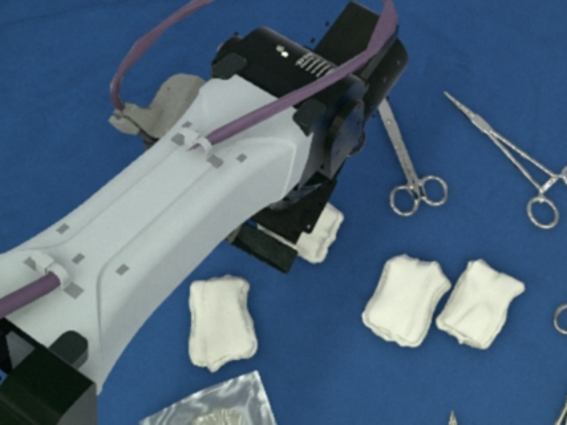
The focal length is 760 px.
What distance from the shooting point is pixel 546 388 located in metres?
0.64

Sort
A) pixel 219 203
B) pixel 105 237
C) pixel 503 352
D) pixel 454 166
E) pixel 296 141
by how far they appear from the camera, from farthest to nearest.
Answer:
pixel 454 166
pixel 503 352
pixel 296 141
pixel 219 203
pixel 105 237

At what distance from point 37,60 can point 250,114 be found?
1.621 feet

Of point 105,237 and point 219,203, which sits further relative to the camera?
point 219,203

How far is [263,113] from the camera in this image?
1.182 ft

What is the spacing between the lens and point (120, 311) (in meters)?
0.31

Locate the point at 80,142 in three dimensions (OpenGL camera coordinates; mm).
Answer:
(-199, 68, -750)

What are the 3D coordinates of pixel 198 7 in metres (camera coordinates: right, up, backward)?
(-0.053, 0.127, -0.475)

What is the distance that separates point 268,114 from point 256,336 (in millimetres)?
354

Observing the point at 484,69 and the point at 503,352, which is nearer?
the point at 503,352

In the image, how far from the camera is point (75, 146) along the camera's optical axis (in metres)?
0.75

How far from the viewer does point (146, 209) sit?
0.34m

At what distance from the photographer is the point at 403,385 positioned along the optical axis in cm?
65.4

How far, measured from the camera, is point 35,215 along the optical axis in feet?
2.40

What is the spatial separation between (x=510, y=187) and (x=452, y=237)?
0.07m

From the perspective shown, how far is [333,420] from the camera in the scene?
25.65 inches

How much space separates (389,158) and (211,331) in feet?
0.75
